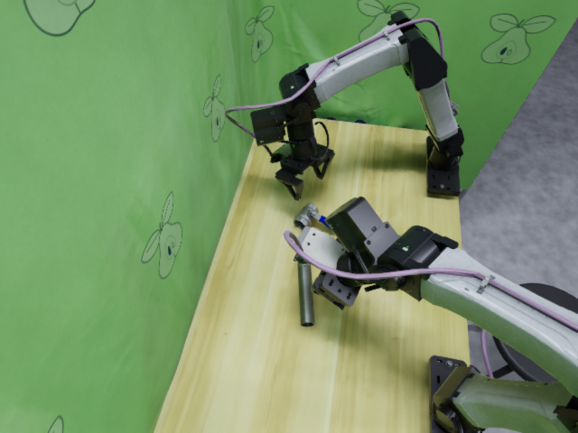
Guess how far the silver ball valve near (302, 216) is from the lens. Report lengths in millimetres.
The camera is 916 mm from the silver ball valve near (302, 216).
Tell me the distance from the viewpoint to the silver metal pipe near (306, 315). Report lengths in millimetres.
About 789 mm.
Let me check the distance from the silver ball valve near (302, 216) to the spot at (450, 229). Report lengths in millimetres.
Roughly 381 mm in a straight line.
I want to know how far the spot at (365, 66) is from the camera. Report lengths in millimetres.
671 mm, roughly.
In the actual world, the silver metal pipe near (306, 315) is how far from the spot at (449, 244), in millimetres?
About 424 mm apart.
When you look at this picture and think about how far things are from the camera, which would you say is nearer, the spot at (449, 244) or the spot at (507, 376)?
The spot at (449, 244) is closer.
